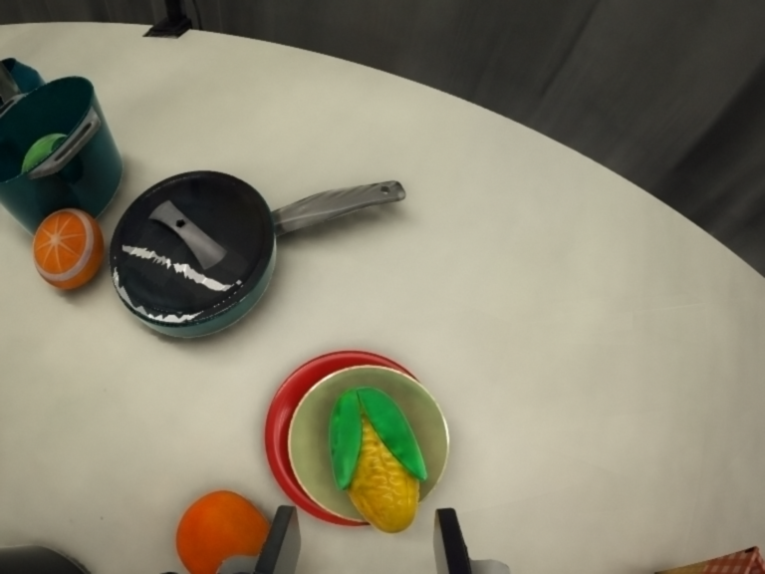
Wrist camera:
Which way is the orange half toy near (x=63, y=264) from the fingertips, left or right, and how far?
(A) 8.0 in to the left
(B) 8.0 in to the right
(A) 8.0 in to the left
Operator check: the spot at pixel (x=648, y=530) left or right of TCP?
(A) left
(B) right
(B) right
Gripper tips nearest to the frying pan near (x=376, y=195) or the spot at pixel (x=426, y=319)?
(A) the spot at pixel (x=426, y=319)
(B) the frying pan near (x=376, y=195)
(A) the spot at pixel (x=426, y=319)
Should the end effector go left or right so it's aligned with the spot at pixel (x=275, y=401)?
(A) right
(B) left
(B) left
How far forward, along the gripper's axis, is the orange half toy near (x=63, y=264) from the tips of the jaws?
(A) 3.0 in
(B) 2.1 in
(A) 3.0 in
Forward distance along the gripper's pointing direction, fingertips to the spot at pixel (x=275, y=401)?
(A) 2.3 in
(B) 3.3 in
(C) 4.8 in
(D) 7.0 in
(B) 3.3 in
By how much should the gripper move forward to bring its tips level with the spot at pixel (x=648, y=530)?
(A) 2.8 in
(B) 4.8 in
(C) 8.2 in
(D) 1.6 in
(A) 2.8 in
